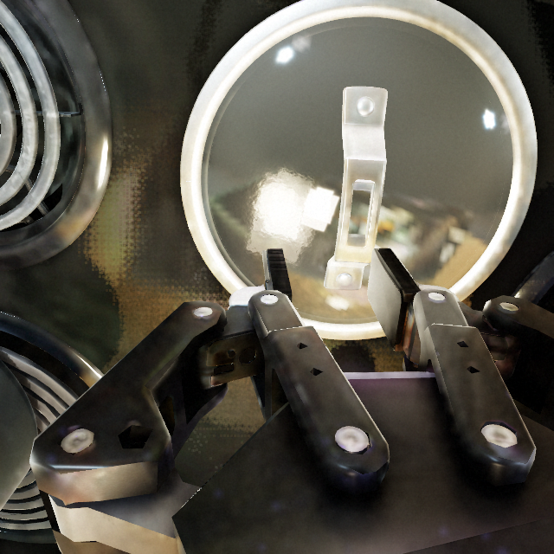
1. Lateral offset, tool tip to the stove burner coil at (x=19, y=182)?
left: 15.0 centimetres
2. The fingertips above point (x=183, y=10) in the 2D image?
no
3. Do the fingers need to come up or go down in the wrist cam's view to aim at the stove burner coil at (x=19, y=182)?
up
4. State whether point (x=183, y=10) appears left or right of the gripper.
left
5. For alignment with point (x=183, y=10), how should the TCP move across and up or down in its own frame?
left: 5.7 centimetres / up: 9.3 centimetres
